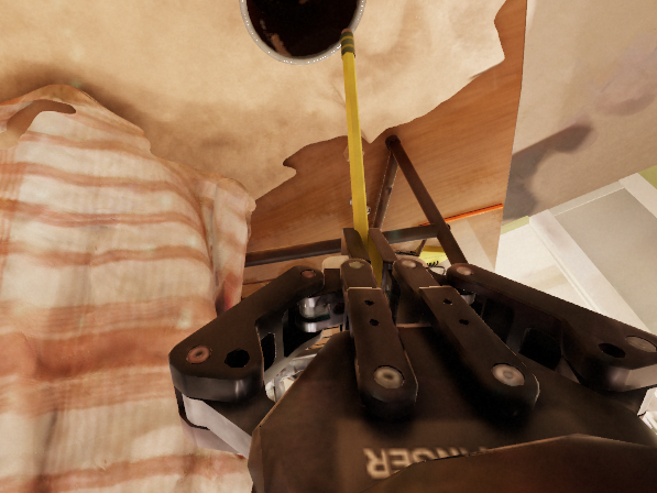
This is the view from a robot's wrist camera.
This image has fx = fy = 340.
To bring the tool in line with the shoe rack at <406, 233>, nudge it right.
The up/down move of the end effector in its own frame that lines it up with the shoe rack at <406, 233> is 0.050 m down.
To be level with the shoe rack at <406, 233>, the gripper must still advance 0.133 m.
